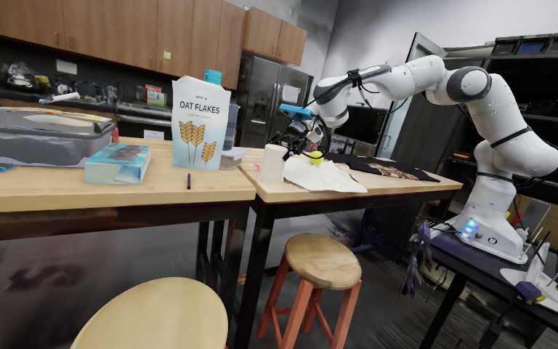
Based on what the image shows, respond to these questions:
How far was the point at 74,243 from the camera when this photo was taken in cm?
153.2

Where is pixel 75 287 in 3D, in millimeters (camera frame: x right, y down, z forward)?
(-1186, 660, 1233)

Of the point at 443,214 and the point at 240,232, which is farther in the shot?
the point at 443,214

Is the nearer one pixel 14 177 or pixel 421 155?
pixel 14 177

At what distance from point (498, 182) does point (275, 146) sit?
31.78 inches

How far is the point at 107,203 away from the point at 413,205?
2214mm

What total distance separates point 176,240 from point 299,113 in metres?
1.611

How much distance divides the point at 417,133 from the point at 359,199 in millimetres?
1397

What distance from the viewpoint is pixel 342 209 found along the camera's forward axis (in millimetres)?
907

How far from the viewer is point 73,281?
1.263 meters

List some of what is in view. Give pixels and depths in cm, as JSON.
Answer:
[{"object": "blue flat box", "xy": [100, 169], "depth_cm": 50.1}, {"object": "food container", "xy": [224, 163], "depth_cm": 77.7}, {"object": "white cloth", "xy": [315, 181], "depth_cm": 84.2}, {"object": "beige cup", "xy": [272, 172], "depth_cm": 73.9}]

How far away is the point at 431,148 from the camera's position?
1.833 metres

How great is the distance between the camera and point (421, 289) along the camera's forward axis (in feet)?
5.950

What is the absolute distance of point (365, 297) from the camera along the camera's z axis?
5.285 ft

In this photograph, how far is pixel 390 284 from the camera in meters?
1.797

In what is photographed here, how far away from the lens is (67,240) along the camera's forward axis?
1550 millimetres

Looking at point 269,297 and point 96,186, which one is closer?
point 96,186

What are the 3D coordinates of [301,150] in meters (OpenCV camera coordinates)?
(0.081, -0.086, 0.744)
